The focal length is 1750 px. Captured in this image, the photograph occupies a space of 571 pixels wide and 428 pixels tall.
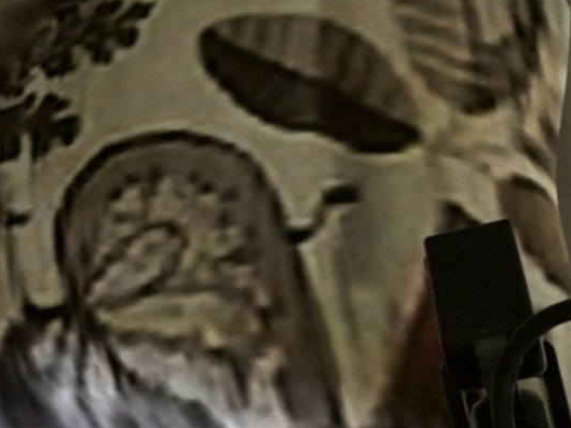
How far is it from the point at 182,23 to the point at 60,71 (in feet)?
0.172

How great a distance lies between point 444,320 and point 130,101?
225 millimetres

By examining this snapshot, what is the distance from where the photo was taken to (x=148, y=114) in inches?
26.05

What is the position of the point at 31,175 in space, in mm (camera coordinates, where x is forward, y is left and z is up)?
(665, 96, 15)

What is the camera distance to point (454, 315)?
1.585 ft

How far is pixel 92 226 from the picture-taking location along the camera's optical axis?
645 millimetres

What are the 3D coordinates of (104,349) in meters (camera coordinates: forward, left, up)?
(0.629, 0.065, -0.049)

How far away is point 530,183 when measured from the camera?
643mm

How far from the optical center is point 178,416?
62.7cm

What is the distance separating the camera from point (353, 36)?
26.10 inches

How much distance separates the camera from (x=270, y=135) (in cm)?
64.3

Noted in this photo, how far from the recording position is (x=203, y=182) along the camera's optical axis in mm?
639

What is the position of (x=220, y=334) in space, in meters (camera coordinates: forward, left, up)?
(0.616, 0.023, -0.043)

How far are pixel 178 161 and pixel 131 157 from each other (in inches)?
0.77

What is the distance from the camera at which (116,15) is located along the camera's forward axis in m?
0.704

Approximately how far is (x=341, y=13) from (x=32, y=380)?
0.182m

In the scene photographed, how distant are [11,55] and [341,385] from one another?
8.33 inches

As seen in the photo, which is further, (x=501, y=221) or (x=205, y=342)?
(x=205, y=342)

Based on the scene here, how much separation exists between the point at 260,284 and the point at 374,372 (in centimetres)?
5.2
